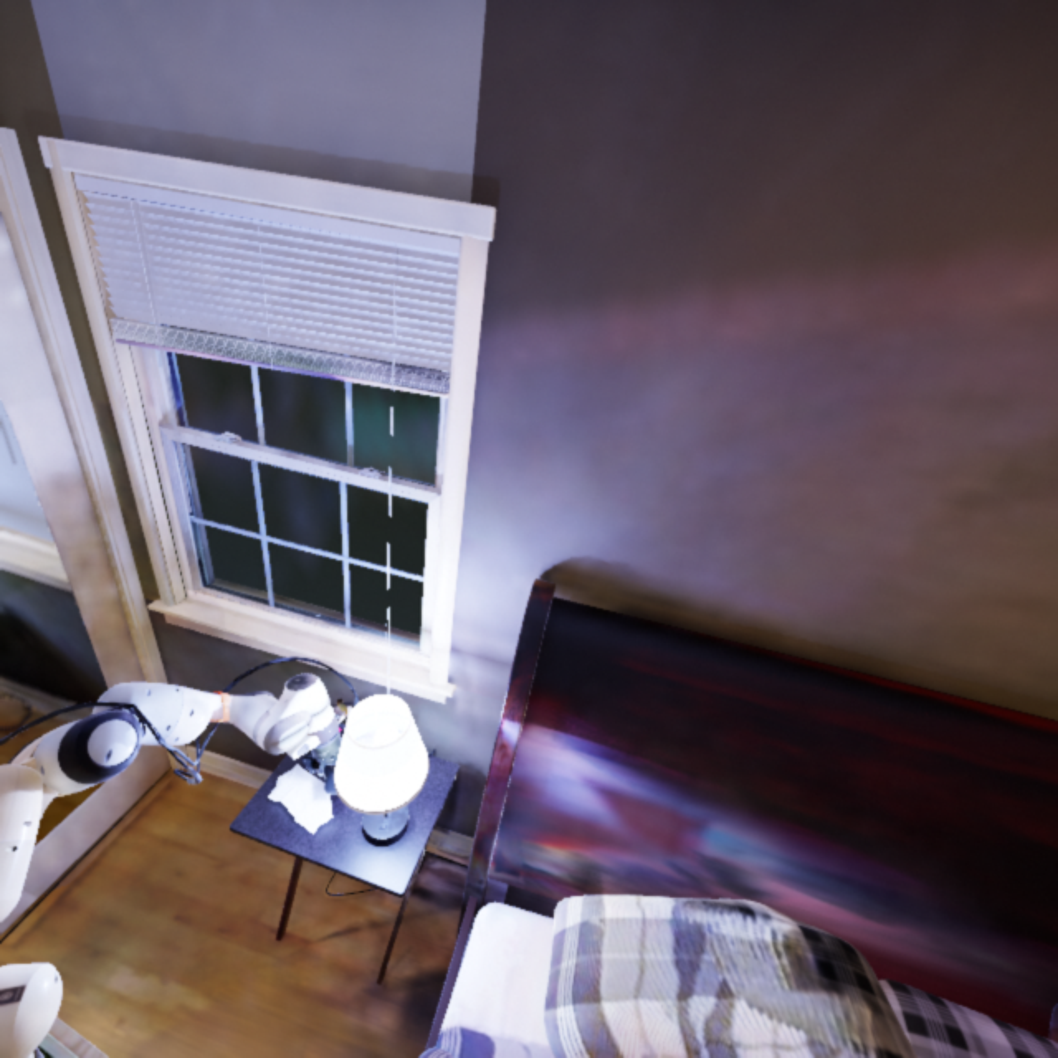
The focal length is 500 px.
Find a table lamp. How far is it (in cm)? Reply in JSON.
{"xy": [379, 791], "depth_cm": 108.7}
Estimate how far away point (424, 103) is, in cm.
88.3
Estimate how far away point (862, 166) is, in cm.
79.2
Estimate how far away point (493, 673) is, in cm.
146.1
